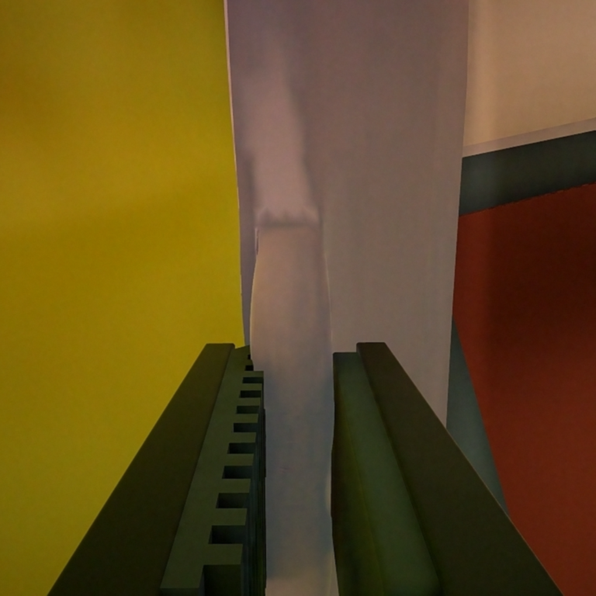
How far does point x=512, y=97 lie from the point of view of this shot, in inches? Maybe 7.2 inches.
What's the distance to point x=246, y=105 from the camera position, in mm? About 78 millimetres.
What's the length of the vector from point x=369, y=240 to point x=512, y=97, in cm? Best guess: 9.6 centimetres.
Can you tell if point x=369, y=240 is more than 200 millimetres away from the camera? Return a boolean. False
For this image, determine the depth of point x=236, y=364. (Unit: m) 0.072 metres, roughly.
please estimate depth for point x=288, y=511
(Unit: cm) Depth: 7.4 centimetres.
